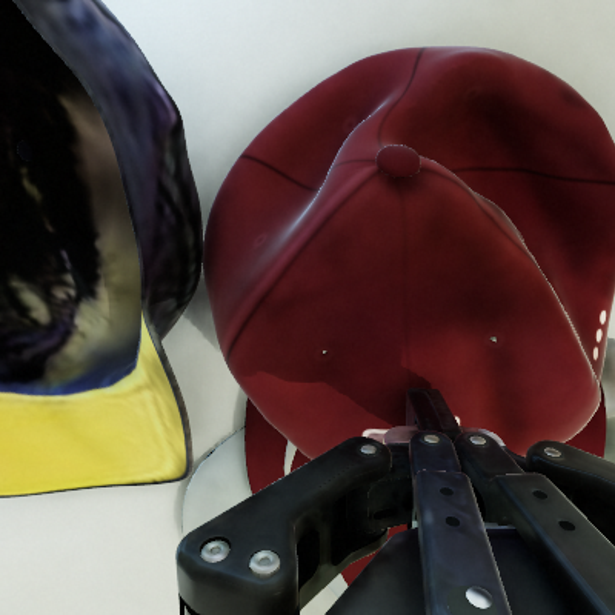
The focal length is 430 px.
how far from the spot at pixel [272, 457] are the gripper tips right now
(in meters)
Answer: Approximately 0.109m.
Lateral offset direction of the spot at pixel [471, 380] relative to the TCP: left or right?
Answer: Right.
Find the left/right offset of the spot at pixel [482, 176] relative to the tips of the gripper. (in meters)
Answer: 0.030m to the right.
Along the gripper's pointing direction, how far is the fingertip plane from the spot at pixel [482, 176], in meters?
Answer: Approximately 0.042m.
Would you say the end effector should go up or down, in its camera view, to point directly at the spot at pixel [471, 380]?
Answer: Up.
